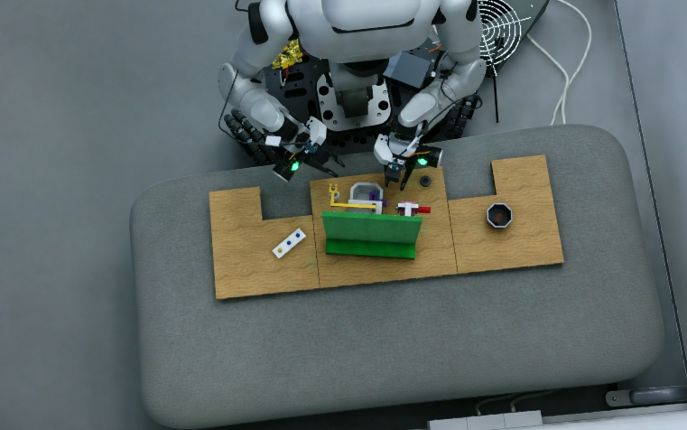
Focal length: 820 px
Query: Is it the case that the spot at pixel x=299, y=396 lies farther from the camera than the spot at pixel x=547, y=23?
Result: No.
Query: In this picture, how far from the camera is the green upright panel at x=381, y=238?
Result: ~6 ft.
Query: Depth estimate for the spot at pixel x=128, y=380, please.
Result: ~7 ft.
